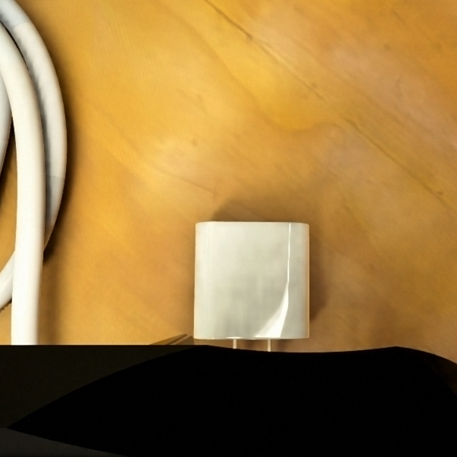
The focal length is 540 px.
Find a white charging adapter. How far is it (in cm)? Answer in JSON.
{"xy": [251, 262], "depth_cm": 19.2}
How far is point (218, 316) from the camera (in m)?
0.189
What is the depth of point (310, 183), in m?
0.225
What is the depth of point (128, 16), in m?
0.226
